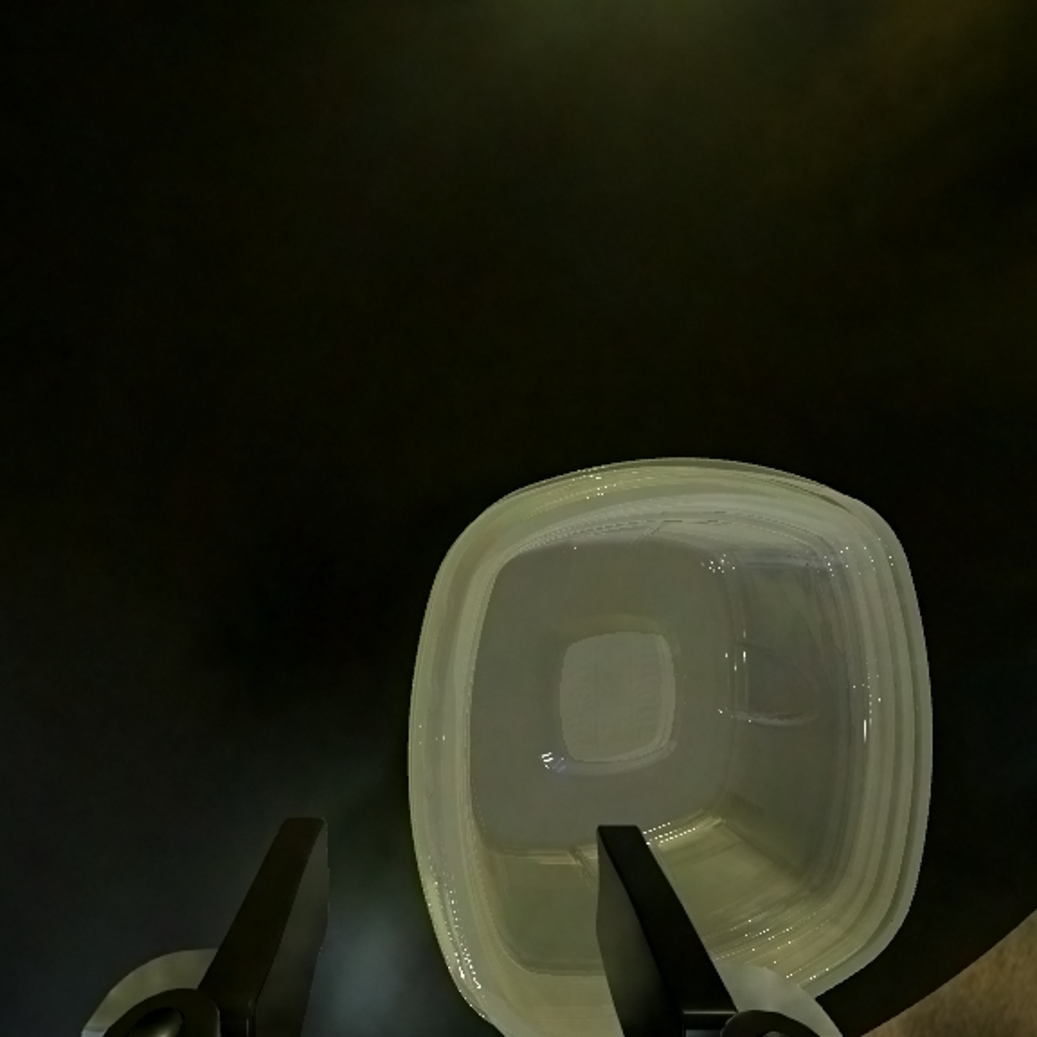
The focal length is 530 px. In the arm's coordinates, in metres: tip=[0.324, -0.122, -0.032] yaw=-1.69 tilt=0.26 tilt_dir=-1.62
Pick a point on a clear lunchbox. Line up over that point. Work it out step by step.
Clear lunchbox: pixel (796, 575)
Spot straight below the gripper: (416, 745)
Error right in the picture ≈ 0.151 m
Error up in the picture ≈ 0.040 m
Picture right, in the arm's axes = (cos(yaw), sin(yaw)) = (cos(-1.69), sin(-1.69)) = (-0.119, -0.993)
Picture up, in the arm's axes = (-sin(yaw), cos(yaw)) = (0.993, -0.119)
Move = error right × picture right + error up × picture up = 0.151 × (-0.119, -0.993) + 0.040 × (0.993, -0.119) = (0.022, -0.155) m
New position = tip + move = (0.324, -0.122) + (0.022, -0.155) = (0.346, -0.277) m
Distance to move = √(0.022² + (-0.155)²) = 0.157 m
Lined up to begin with (within 0.02 m)? 0.157 ≥ 0.02, so no
